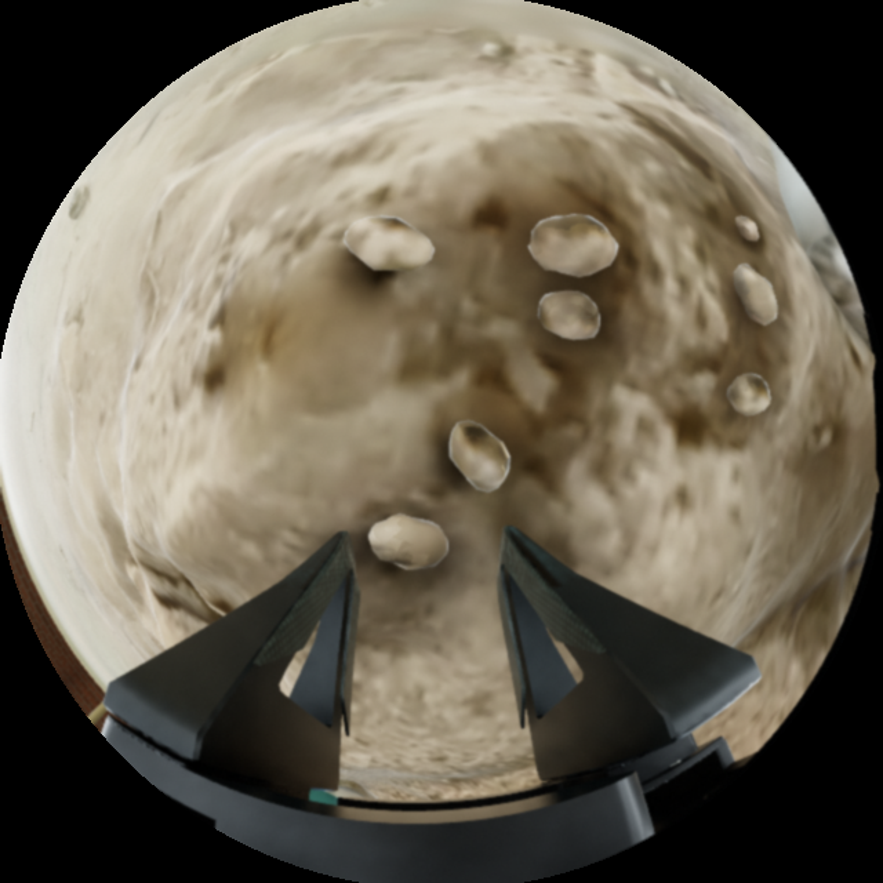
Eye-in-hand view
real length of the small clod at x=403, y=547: 1 inch
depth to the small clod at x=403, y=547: 3 inches
